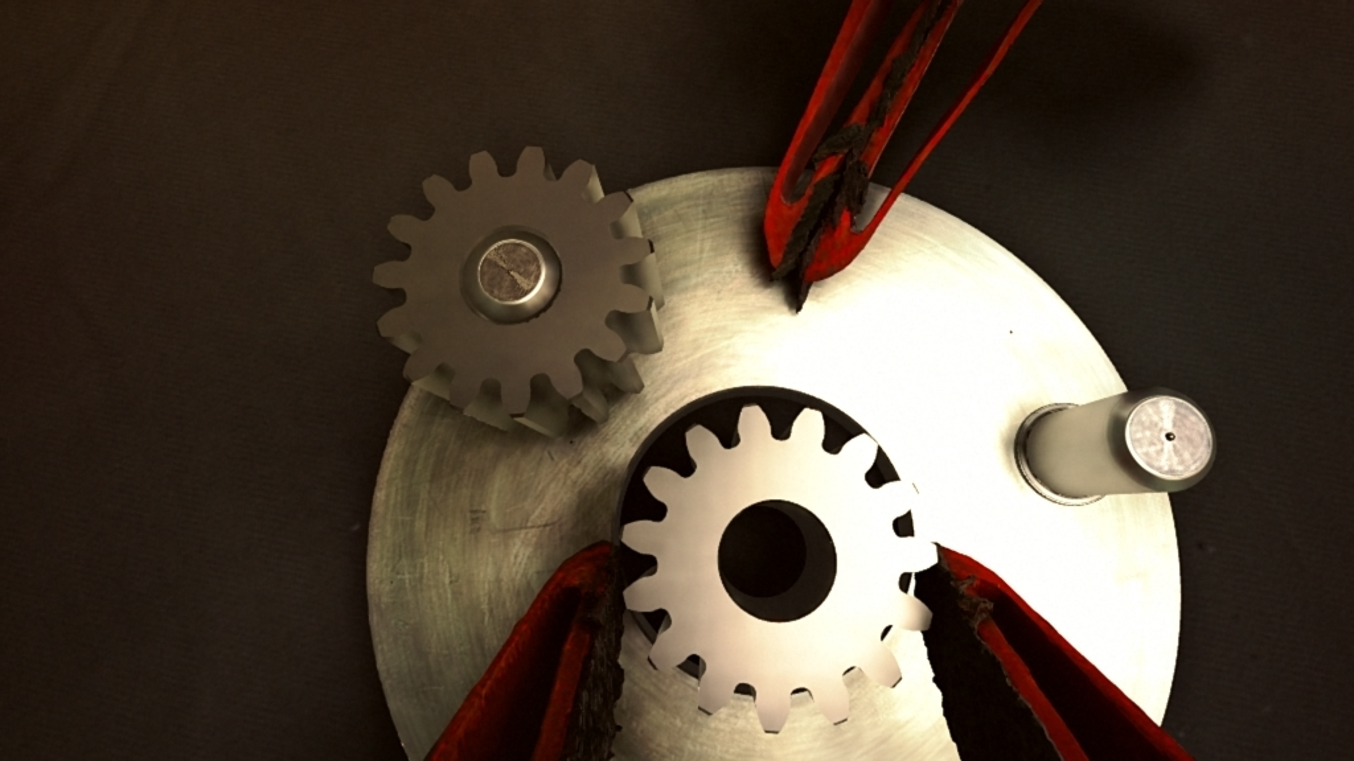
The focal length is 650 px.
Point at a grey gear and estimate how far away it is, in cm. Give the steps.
Pixel: (583, 230)
Opposite edges: (408, 249), (662, 334)
Size in pixels = √((662 − 408)² + (334 − 249)²) = 268 px
Actual size ≈ 4.0 cm
Depth = focal length × actual size / size in pixels = 650 × 4.0 / 268 = 9.7 cm
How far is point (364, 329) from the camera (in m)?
0.131
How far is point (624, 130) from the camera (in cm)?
13.7
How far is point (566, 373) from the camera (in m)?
0.092
